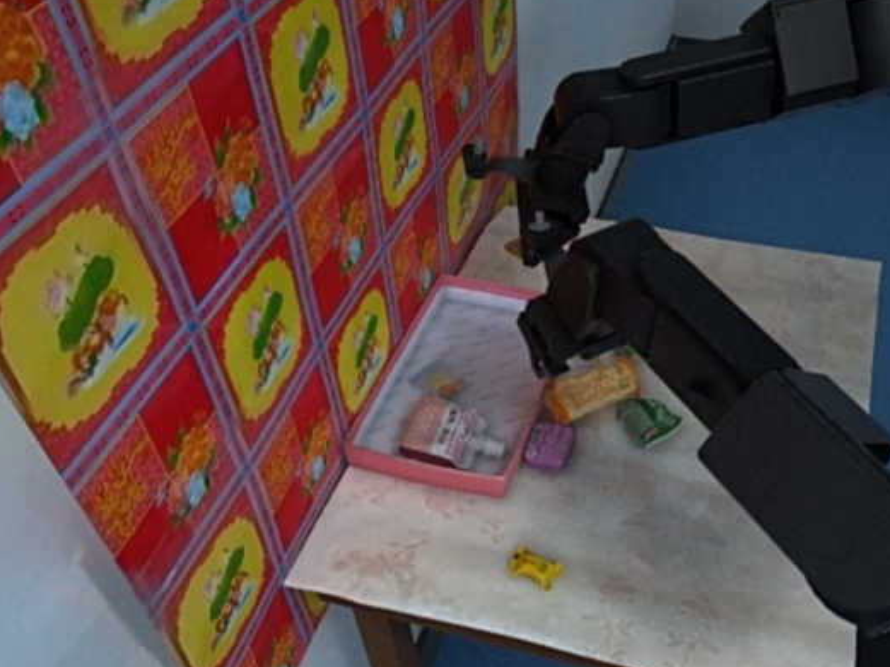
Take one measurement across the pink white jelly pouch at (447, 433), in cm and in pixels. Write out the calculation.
Physical size ≈ 8.5 cm
Opposite edges: (408, 424), (488, 444)
Size in pixels = sqrt((488 - 408)^2 + (444 - 424)^2) = 82 px
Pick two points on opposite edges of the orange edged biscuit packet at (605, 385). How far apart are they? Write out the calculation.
Physical size ≈ 10.4 cm
Opposite edges: (551, 405), (637, 374)
Size in pixels = sqrt((637 - 551)^2 + (405 - 374)^2) = 91 px
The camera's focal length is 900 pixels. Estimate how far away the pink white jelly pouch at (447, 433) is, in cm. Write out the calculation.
Distance from the camera = focal length * physical size / size in pixels = 900 * 8.5 / 82 = 93.3 cm
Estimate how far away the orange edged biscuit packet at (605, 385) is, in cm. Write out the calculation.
Distance from the camera = focal length * physical size / size in pixels = 900 * 10.4 / 91 = 102.9 cm
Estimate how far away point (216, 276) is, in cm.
63.7
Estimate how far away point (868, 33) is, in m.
0.888
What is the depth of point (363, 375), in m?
0.940
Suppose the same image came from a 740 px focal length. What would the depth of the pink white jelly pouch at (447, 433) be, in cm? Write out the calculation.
Distance from the camera = focal length * physical size / size in pixels = 740 * 8.5 / 82 = 76.7 cm
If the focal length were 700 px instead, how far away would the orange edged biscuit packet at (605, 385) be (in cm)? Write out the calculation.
Distance from the camera = focal length * physical size / size in pixels = 700 * 10.4 / 91 = 80.0 cm
